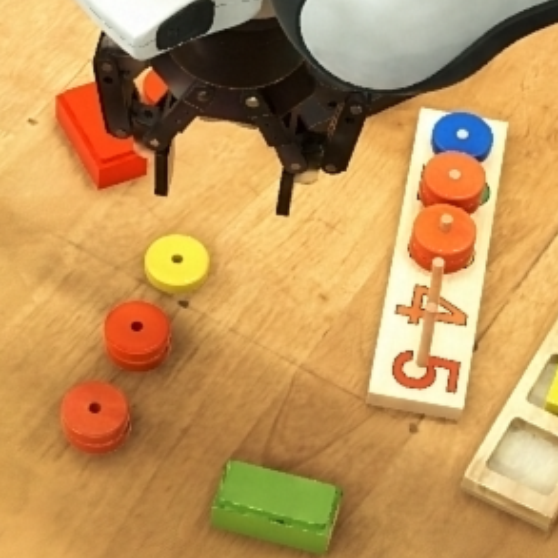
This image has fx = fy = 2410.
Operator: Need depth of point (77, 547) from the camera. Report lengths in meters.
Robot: 1.27 metres
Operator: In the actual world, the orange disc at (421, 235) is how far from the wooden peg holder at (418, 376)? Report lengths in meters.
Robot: 0.09 metres
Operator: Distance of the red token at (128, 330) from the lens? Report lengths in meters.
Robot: 1.34 metres
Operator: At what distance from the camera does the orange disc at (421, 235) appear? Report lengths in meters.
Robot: 1.38 metres
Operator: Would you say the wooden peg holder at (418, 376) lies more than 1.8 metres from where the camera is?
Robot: no
